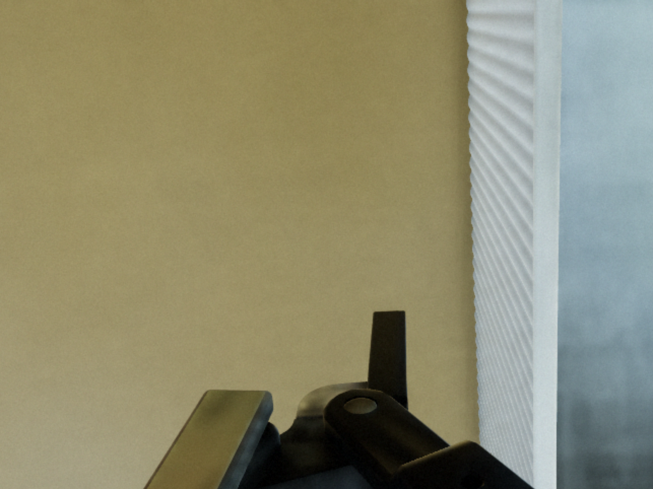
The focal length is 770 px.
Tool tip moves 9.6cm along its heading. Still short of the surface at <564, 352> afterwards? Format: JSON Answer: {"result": true}
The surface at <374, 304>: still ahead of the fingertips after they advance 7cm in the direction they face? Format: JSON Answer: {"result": true}
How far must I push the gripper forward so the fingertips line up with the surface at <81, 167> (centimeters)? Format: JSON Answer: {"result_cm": 15.3}
